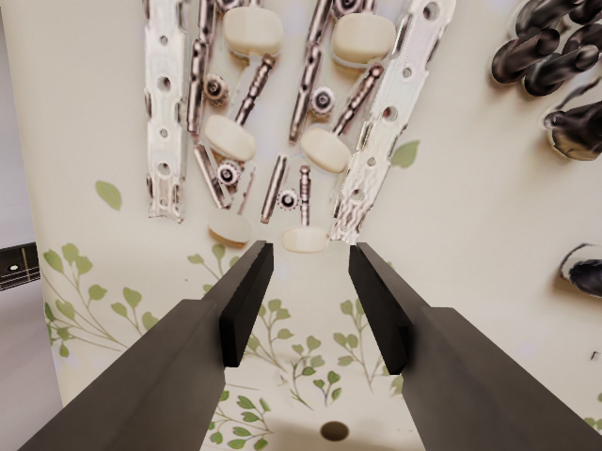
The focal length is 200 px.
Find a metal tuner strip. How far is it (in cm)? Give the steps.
Location: (420, 49)
Endpoints: (370, 110), (407, 126)
Apparent size = sqrt((407 - 370)**2 + (126 - 110)**2) = 40 px
Actual size ~ 1.6 cm
Distance from the camera = focal length * actual size / apparent size = 200 * 1.6 / 40 = 8.0 cm
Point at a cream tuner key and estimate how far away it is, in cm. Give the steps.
Location: (301, 243)
Endpoints: (305, 165), (305, 253)
Apparent size = 253 - 165 = 88 px
Actual size ~ 4.1 cm
Distance from the camera = focal length * actual size / apparent size = 200 * 4.1 / 88 = 9.3 cm
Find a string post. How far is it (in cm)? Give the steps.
Location: (281, 163)
Endpoints: (264, 223), (283, 152)
Apparent size = sqrt((283 - 264)**2 + (223 - 152)**2) = 73 px
Actual size ~ 3.4 cm
Distance from the camera = focal length * actual size / apparent size = 200 * 3.4 / 73 = 9.3 cm
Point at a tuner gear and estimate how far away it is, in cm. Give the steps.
Location: (327, 106)
Endpoints: (311, 107), (334, 93)
Apparent size = sqrt((334 - 311)**2 + (107 - 93)**2) = 27 px
Actual size ~ 1.1 cm
Distance from the camera = focal length * actual size / apparent size = 200 * 1.1 / 27 = 8.1 cm
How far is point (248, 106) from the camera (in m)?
0.082
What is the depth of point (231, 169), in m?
0.090
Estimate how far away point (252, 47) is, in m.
0.076
